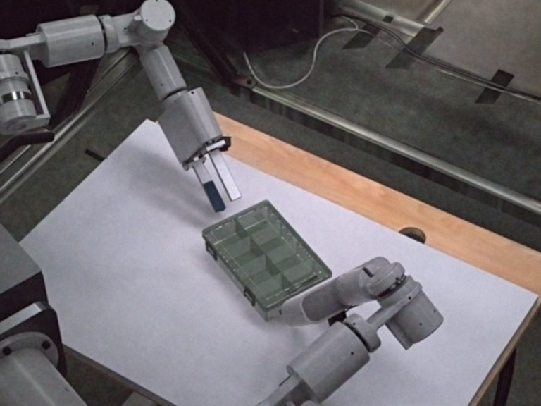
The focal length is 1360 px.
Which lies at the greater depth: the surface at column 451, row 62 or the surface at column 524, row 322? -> the surface at column 451, row 62
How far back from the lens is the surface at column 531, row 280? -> 228 cm
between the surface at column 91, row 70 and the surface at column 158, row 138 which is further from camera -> the surface at column 91, row 70
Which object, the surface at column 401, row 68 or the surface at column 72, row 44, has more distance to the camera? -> the surface at column 401, row 68
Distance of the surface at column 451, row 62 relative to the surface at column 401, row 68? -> 14 cm
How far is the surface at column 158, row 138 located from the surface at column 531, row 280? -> 72 cm
